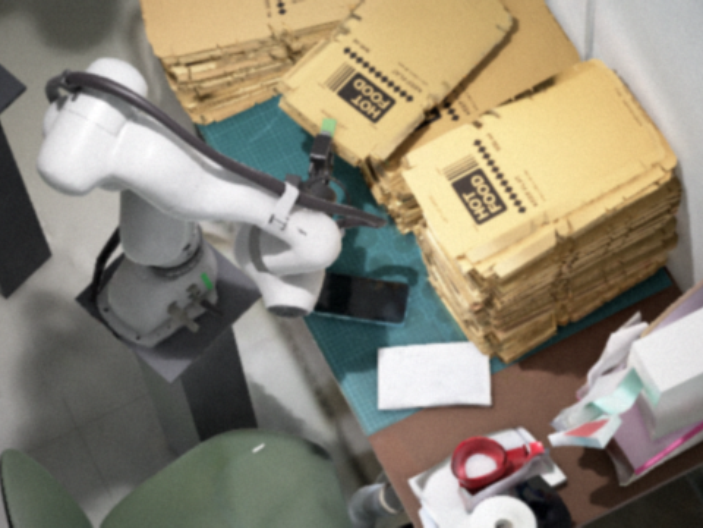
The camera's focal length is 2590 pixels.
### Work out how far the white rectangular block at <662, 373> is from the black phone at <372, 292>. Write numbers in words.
sixty-four centimetres

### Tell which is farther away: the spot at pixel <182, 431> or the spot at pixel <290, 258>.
the spot at pixel <182, 431>

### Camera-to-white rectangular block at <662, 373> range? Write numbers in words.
four hundred eleven centimetres

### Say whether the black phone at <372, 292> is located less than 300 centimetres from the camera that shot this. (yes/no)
no

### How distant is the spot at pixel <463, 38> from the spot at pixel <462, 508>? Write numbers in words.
eighty centimetres

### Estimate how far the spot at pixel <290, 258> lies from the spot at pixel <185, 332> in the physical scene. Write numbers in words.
forty-seven centimetres

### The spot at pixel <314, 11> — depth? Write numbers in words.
four hundred sixty centimetres

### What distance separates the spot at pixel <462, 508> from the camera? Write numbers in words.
four hundred thirty-six centimetres

